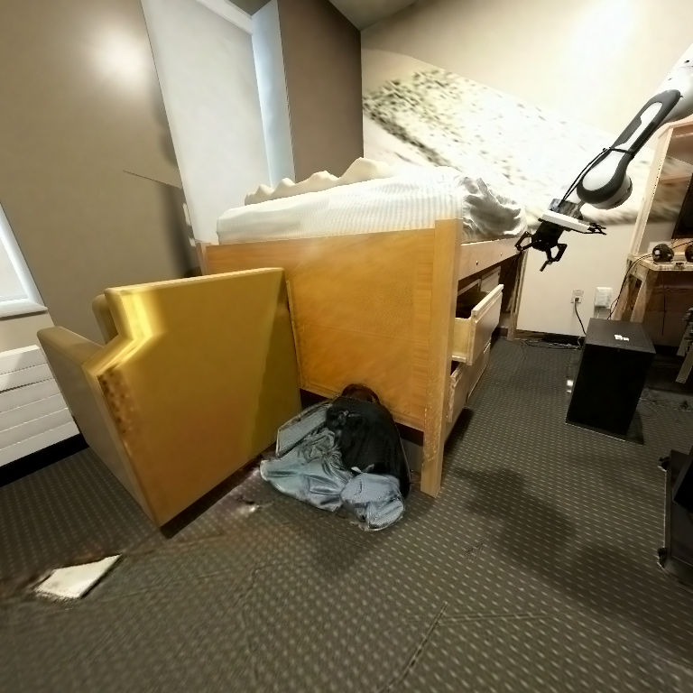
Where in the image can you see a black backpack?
[378, 443]

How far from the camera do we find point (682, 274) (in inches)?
70.62

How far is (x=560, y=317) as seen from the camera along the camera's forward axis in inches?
97.98

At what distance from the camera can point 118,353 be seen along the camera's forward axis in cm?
76.2

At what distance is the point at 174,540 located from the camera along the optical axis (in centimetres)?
99.4

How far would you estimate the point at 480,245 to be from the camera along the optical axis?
3.433ft

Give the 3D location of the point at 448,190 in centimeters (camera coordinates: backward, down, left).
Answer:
(-86.4, -48.5, -31.9)

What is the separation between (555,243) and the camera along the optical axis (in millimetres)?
961

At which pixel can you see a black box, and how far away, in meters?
(609, 395), 1.336 meters

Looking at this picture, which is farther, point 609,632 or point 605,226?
point 605,226

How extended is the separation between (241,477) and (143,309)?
2.764 feet

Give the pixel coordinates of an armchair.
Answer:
(228, 364)

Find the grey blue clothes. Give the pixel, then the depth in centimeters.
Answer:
(328, 480), 112.6 centimeters

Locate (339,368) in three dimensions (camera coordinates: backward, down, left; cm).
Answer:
(-123.2, 9.8, 3.0)

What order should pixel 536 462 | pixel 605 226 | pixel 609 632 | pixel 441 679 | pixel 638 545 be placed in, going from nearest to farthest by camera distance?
pixel 441 679 → pixel 609 632 → pixel 638 545 → pixel 536 462 → pixel 605 226

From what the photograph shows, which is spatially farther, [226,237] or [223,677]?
[226,237]

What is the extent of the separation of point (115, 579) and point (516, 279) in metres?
3.103

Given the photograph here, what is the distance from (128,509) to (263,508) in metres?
0.556

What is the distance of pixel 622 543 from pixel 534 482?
11.13 inches

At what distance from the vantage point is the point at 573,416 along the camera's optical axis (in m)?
1.456

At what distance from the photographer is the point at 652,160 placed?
75.51 inches
